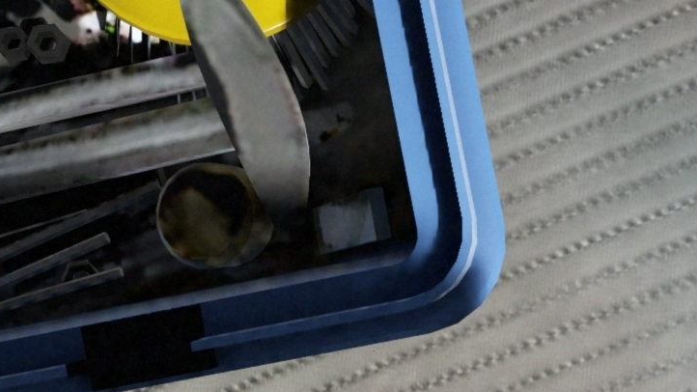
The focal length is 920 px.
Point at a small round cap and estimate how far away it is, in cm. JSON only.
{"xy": [206, 208], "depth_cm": 22.8}
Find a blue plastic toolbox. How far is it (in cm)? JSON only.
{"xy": [419, 87], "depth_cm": 18.1}
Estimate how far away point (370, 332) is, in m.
0.185
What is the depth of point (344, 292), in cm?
18.2
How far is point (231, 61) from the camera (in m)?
0.192
